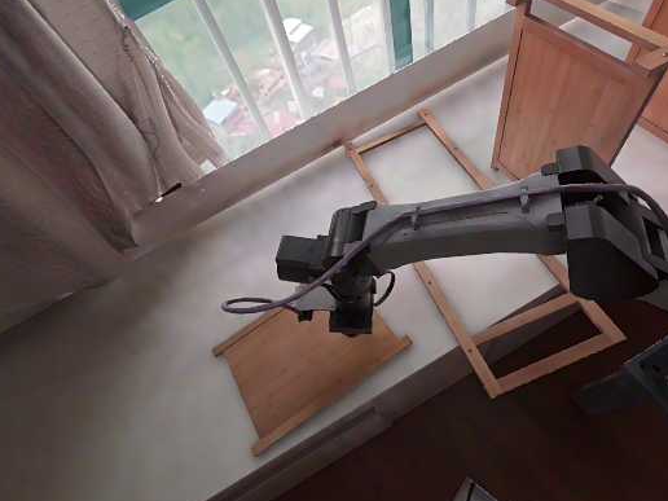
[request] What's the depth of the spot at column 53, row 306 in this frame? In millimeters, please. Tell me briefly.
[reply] Approximately 883 millimeters.
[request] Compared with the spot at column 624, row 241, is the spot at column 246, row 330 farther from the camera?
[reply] Yep.
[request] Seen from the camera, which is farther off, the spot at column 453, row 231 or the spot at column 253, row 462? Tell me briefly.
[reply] The spot at column 253, row 462 is further.
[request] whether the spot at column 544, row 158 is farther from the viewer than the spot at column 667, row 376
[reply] Yep.
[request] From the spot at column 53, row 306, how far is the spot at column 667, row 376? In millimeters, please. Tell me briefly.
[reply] The distance is about 1240 millimeters.
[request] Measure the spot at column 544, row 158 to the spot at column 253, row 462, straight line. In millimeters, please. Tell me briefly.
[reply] approx 720 millimeters
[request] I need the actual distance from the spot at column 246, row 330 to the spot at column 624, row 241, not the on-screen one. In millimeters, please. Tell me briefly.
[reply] About 615 millimeters, straight-line.
